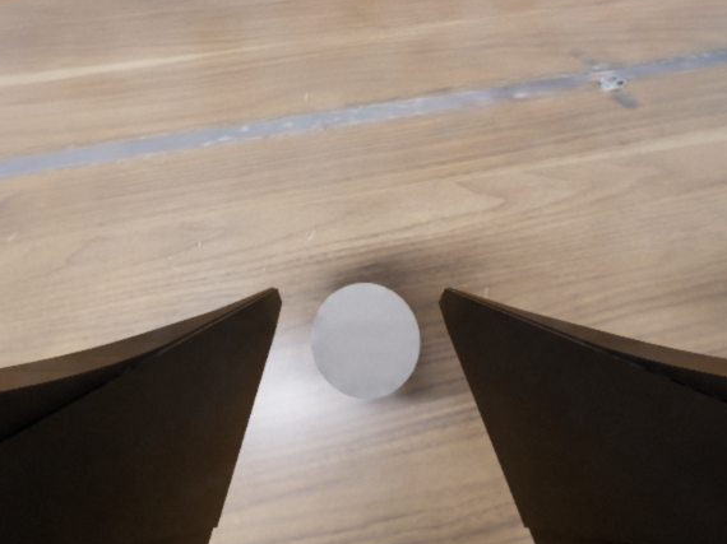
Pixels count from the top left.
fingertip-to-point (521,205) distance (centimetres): 16.0
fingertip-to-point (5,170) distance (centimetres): 31.1
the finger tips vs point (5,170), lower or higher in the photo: lower
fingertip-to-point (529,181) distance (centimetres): 17.9
